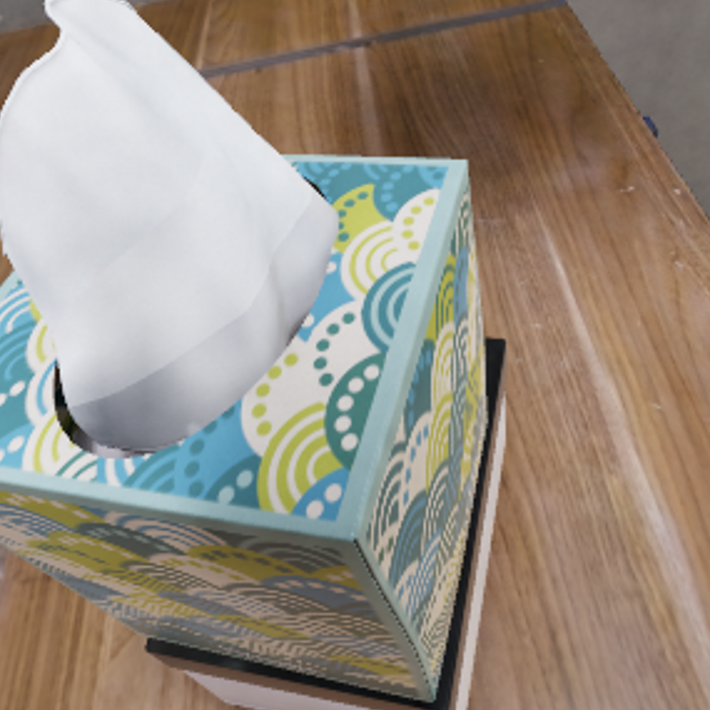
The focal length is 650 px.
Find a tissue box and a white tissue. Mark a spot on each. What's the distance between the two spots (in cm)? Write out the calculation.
Tissue box: pixel (369, 514), depth ≈ 11.9 cm
White tissue: pixel (148, 305), depth ≈ 12.8 cm
Gap in the image plane ≈ 5.9 cm
Depth gap = 12.8 − 11.9 = 0.9 cm
Distance = √(gap in the image plane² + depth gap²) = √(5.9² + 0.9²) = 6.0 cm
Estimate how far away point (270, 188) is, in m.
0.14
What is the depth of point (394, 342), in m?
0.14
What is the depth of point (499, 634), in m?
0.30
